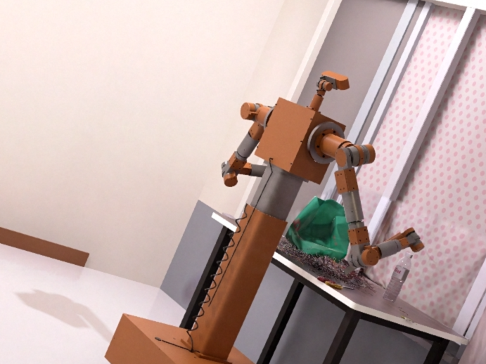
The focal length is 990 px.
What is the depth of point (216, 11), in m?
5.86
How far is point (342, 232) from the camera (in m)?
4.84
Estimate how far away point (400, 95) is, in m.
5.14
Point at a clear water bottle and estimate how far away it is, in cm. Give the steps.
Pixel: (392, 289)
Edge pixels: (388, 300), (407, 257)
Size in pixels = √((407 − 388)² + (300 − 257)²) = 47 px
True size ≈ 20.8 cm
Depth = focal length × true size / size in pixels = 990 × 20.8 / 47 = 438.1 cm
